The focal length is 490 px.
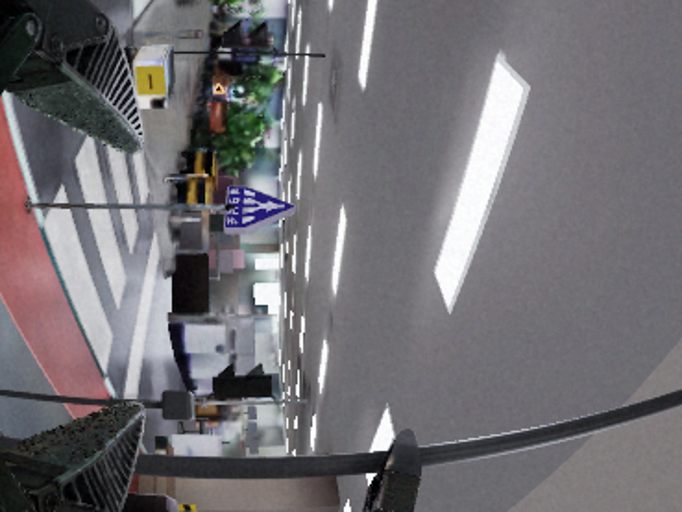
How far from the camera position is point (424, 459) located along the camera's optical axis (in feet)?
1.214

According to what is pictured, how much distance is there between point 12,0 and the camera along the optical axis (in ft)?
0.286

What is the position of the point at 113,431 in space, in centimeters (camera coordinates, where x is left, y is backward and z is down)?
(7.2, -14.1, 5.8)

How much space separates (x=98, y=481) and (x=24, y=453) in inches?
0.89

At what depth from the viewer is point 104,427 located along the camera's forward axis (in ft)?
0.474

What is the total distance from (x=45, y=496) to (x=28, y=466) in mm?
15

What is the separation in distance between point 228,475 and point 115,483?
0.781 ft

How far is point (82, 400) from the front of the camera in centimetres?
119.2

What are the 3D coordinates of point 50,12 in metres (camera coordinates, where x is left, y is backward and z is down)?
(0.074, -0.098, -0.059)

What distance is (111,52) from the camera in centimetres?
13.5

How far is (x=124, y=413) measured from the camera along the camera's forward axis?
16.0 cm

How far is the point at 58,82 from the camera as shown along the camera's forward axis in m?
0.114

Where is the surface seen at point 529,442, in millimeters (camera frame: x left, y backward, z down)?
(-159, -383, 163)

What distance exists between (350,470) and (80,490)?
0.277 metres

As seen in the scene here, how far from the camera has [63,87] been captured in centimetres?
11.9

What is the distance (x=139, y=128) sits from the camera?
16.2 cm
